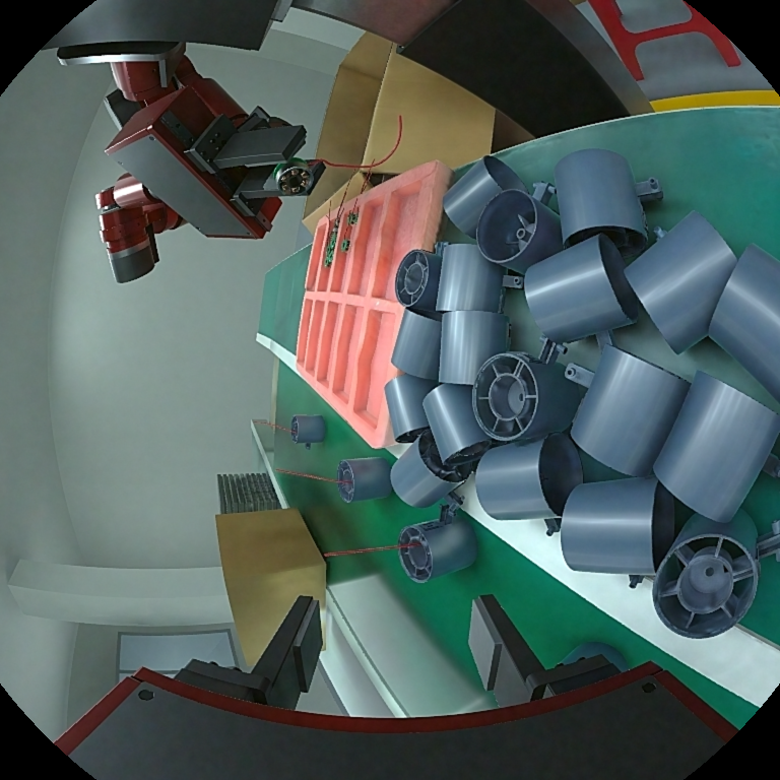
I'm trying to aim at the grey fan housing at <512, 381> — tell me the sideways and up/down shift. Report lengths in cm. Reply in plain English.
Relative to where the gripper currently aims, the grey fan housing at <512, 381> lies 7.8 centimetres right and 11.9 centimetres up.
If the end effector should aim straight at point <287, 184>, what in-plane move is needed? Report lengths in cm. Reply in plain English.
For the TCP to aim directly at point <287, 184>, the required in-plane correction is 6.5 centimetres left and 23.5 centimetres up.
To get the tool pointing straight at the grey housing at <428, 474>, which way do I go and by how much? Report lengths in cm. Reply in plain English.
The in-plane displacement between the gripper axis and the grey housing at <428, 474> amounts to 2.7 centimetres right and 5.1 centimetres up.
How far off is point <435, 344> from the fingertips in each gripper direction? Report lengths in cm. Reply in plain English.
Relative to the gripper's fingertips, point <435, 344> is positioned 3.6 centimetres right, 15.7 centimetres up and 14.4 centimetres forward.
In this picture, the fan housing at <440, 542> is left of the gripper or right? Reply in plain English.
For alignment with the fan housing at <440, 542>, the direction of travel is right.
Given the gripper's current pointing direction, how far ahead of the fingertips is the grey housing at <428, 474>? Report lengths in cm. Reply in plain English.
For the fingertips to be even with the grey housing at <428, 474>, the arm must advance 12.2 centimetres.
